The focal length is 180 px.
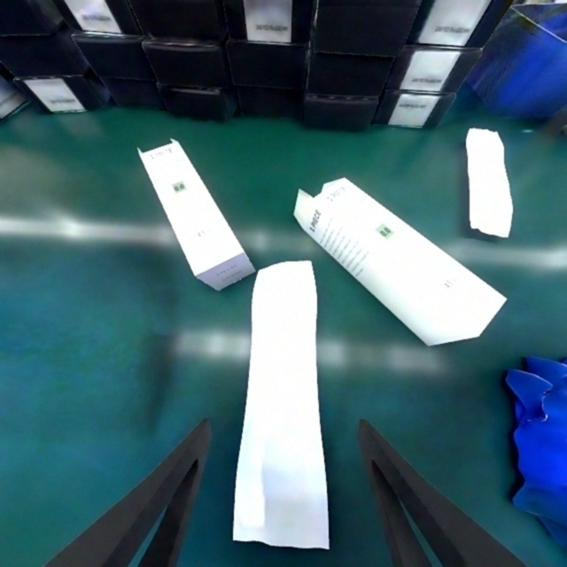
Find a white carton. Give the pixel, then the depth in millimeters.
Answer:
(402, 266), 143 millimeters

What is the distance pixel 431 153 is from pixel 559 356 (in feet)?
0.870

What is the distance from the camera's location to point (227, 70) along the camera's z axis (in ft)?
0.771

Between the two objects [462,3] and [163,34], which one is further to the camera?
[163,34]

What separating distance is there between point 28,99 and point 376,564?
2.288ft

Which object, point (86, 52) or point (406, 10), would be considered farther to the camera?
point (86, 52)

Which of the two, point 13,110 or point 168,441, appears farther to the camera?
point 13,110

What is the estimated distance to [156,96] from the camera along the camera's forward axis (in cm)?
27.8

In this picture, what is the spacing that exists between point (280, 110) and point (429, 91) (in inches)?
7.96

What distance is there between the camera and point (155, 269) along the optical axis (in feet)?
0.612

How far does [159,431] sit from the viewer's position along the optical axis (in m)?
0.137

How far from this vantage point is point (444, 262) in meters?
0.144

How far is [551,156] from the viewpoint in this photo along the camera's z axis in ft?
0.830

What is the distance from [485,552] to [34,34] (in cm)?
53.3

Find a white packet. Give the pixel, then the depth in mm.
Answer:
[283,509], 108 mm

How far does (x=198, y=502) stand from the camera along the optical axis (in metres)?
0.122

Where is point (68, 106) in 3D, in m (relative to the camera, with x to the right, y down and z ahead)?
(-0.334, -0.275, 0.283)

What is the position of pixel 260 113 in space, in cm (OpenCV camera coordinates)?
(-3.5, -26.3, 28.2)

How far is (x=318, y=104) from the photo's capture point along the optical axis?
9.75 inches
